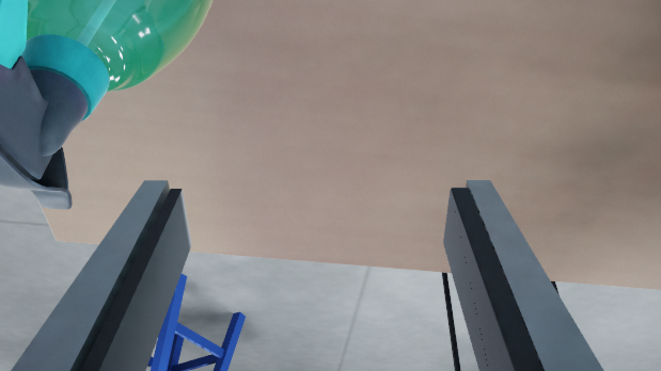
the spot at pixel 19,113/the spot at pixel 416,32 closer to camera ... the spot at pixel 19,113
more distant of the spot at pixel 362,121 / the spot at pixel 497,41 ... the spot at pixel 362,121
the spot at pixel 655,283 depth estimate ... 53.5 centimeters
depth difference (the spot at pixel 85,174 farther than the spot at pixel 478,79) ... 7.8 centimeters
